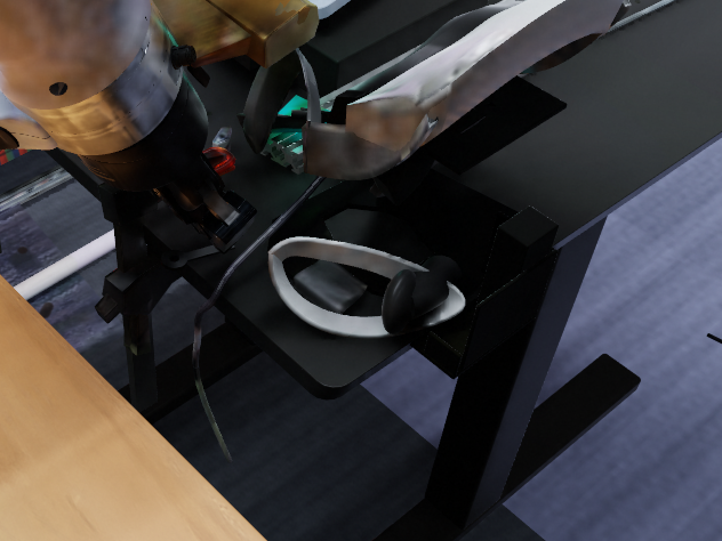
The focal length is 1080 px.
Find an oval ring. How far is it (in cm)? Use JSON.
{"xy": [439, 296], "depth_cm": 67.5}
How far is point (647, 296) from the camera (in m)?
1.867
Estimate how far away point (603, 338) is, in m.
1.803
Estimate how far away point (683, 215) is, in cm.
200.2
